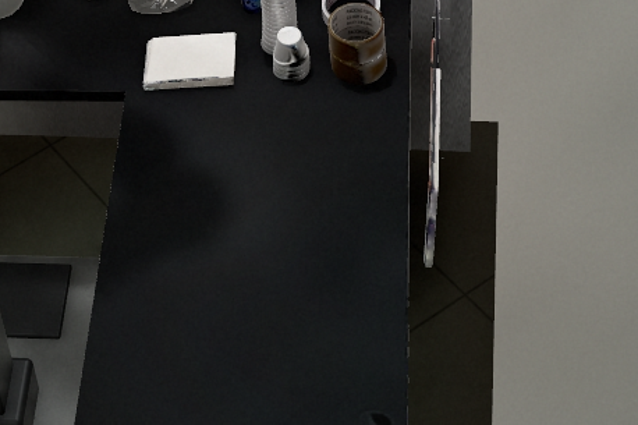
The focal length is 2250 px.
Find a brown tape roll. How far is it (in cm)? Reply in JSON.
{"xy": [354, 18], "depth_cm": 344.9}
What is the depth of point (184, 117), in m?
3.427
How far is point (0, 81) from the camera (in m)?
3.507
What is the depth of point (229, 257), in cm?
324.4
